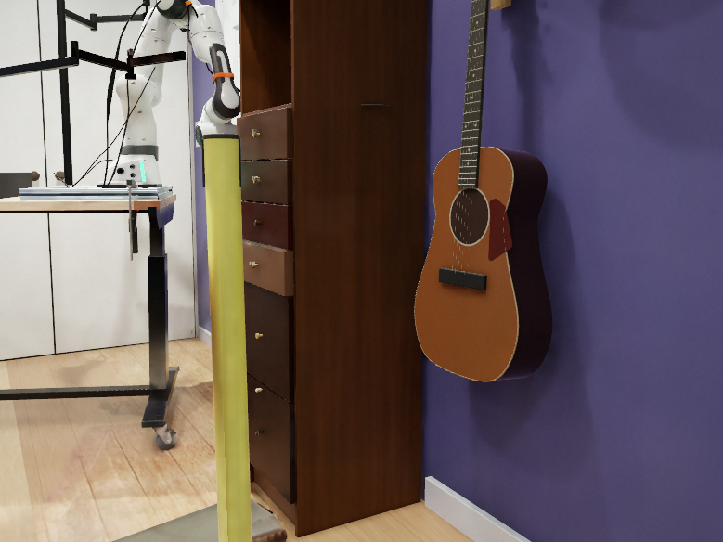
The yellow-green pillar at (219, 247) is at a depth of 1.15 m.
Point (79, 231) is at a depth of 3.29 m.
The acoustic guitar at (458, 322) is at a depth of 1.46 m.
